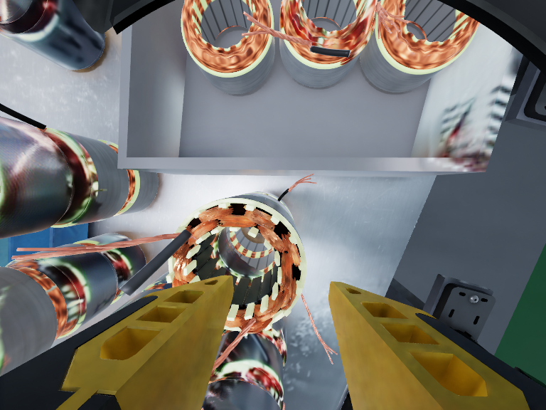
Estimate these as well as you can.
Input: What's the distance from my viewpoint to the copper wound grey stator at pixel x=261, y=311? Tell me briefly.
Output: Approximately 11.8 cm.
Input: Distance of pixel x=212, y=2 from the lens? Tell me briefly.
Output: Depth: 19.2 cm.
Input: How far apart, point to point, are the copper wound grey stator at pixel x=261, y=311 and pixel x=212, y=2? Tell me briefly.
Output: Roughly 33.8 cm in a straight line.
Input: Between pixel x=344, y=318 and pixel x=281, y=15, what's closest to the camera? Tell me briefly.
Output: I'd say pixel x=344, y=318.
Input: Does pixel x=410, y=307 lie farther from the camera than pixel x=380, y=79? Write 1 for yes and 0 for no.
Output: 0
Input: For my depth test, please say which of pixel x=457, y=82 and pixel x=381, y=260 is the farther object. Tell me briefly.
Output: Pixel x=381, y=260 is farther.
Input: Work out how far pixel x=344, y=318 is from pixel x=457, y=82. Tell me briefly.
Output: Roughly 29.8 cm in a straight line.
